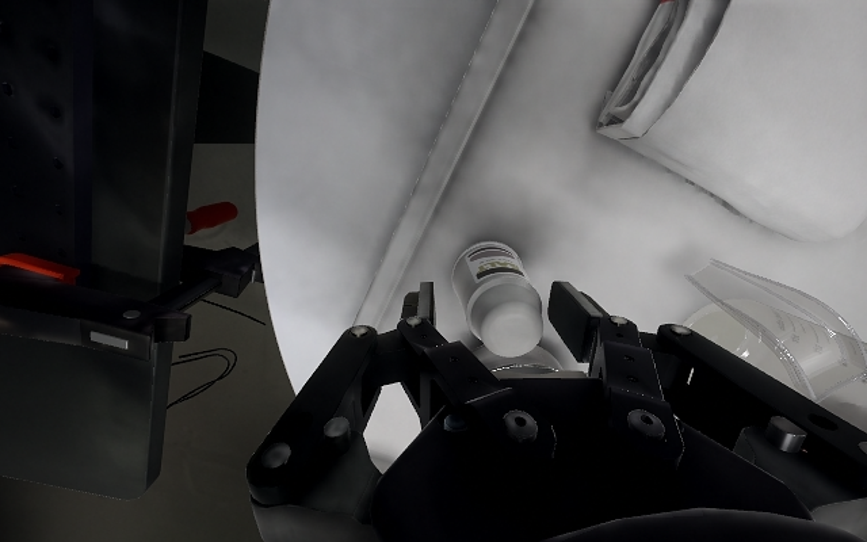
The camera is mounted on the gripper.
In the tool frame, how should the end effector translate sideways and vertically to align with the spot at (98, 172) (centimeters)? left: 21.2, up: 5.8
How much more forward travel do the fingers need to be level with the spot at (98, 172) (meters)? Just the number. 0.039
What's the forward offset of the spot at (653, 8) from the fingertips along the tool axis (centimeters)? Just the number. 4.5
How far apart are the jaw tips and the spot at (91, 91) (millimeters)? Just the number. 226
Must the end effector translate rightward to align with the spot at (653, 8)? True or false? True.
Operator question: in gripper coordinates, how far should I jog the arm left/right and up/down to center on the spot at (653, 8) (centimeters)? right: 8.0, up: 13.4
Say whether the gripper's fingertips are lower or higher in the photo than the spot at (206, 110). Lower.
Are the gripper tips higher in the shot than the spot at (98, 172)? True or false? False.
